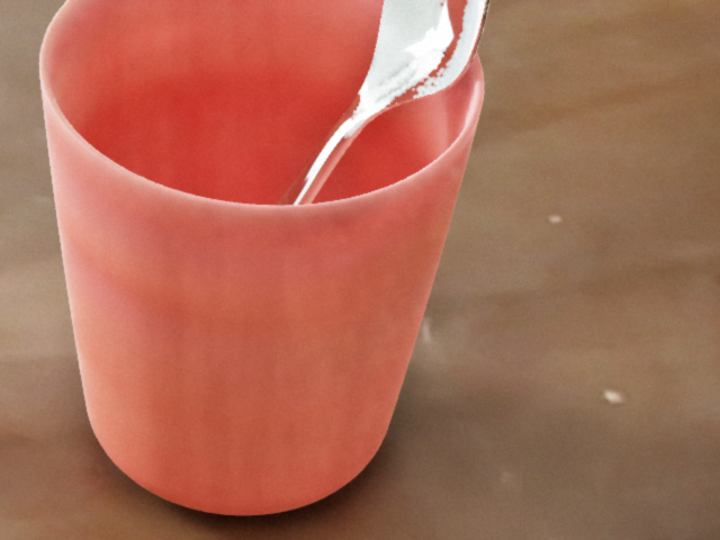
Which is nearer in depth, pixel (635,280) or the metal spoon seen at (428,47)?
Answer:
the metal spoon seen at (428,47)
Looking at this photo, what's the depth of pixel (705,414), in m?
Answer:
Depth: 0.561m.
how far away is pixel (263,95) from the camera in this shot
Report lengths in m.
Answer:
I'd say 0.537m.
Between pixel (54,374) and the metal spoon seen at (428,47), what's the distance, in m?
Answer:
The distance is about 0.103m.
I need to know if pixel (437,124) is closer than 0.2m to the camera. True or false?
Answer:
False
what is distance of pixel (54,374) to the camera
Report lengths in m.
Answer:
0.554m.
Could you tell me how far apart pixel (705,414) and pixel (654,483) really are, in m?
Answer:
Around 0.023m, point to point.
